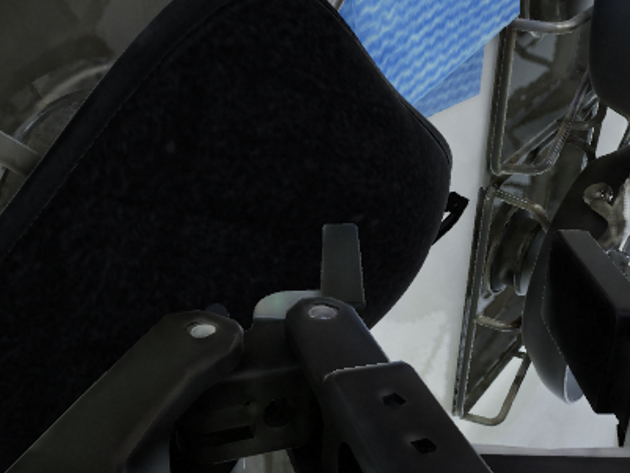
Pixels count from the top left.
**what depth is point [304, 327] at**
About 12 cm.

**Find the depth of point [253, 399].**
About 12 cm.

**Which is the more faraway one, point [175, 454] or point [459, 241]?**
Point [459, 241].

